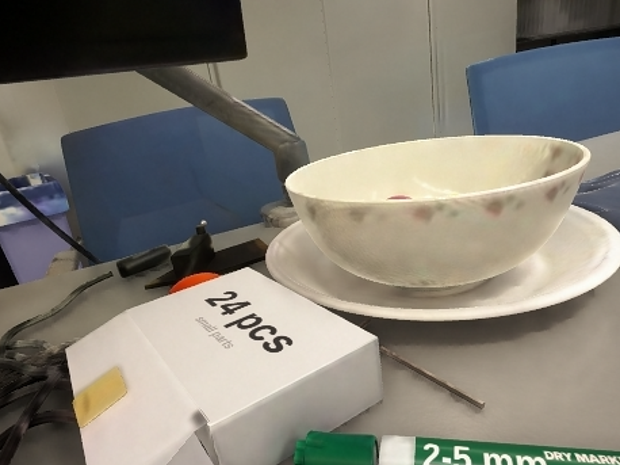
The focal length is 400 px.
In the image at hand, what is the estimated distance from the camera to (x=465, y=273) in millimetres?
207

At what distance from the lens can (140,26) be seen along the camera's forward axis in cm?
25.7

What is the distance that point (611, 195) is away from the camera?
1.128 ft

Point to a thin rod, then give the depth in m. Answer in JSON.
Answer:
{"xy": [439, 381], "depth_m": 0.176}

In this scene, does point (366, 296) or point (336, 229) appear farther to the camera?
point (366, 296)

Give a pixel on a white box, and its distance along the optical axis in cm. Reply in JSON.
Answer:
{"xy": [249, 343], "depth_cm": 17.2}

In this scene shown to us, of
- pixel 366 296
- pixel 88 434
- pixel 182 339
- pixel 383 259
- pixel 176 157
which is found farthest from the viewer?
pixel 176 157

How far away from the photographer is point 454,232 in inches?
7.41

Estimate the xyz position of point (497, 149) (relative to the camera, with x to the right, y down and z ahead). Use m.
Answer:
(0.141, -0.062, 0.307)

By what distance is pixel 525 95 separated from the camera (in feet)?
3.151

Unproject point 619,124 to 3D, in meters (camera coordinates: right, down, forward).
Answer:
(0.726, -0.254, 0.966)

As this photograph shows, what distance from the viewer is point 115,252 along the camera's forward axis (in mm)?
763

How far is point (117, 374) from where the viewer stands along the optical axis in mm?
166

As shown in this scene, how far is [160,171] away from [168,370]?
725 millimetres

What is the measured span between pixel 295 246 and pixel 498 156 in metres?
0.168

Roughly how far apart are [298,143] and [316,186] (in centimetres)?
14.1

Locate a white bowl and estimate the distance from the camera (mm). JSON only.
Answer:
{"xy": [478, 221], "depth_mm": 185}

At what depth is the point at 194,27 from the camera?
0.274m

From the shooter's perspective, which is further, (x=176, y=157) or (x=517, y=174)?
(x=176, y=157)

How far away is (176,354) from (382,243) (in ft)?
0.363
